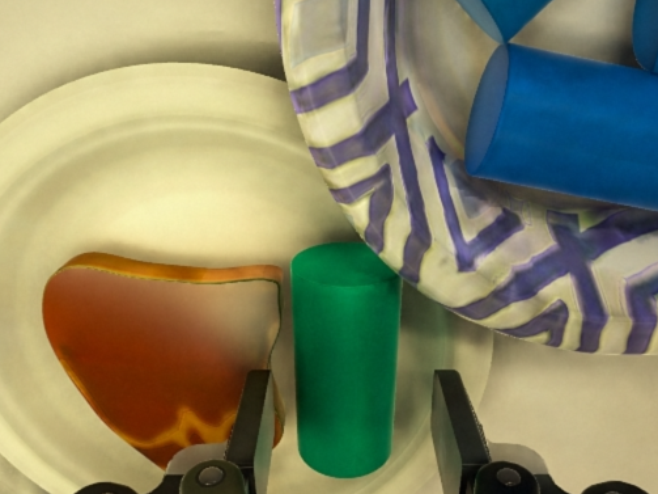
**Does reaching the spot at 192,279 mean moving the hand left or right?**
Left

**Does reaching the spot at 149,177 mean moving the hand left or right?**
Left

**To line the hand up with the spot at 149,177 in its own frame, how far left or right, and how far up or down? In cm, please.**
Left 5.3 cm and up 5.7 cm

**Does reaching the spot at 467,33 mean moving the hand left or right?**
Right

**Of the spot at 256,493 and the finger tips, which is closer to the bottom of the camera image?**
The spot at 256,493

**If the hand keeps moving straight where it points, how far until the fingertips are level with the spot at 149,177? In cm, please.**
1.5 cm

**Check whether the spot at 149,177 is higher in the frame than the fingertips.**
Yes

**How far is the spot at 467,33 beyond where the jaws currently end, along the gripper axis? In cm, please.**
1.5 cm

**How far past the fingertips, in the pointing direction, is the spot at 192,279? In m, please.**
0.007 m

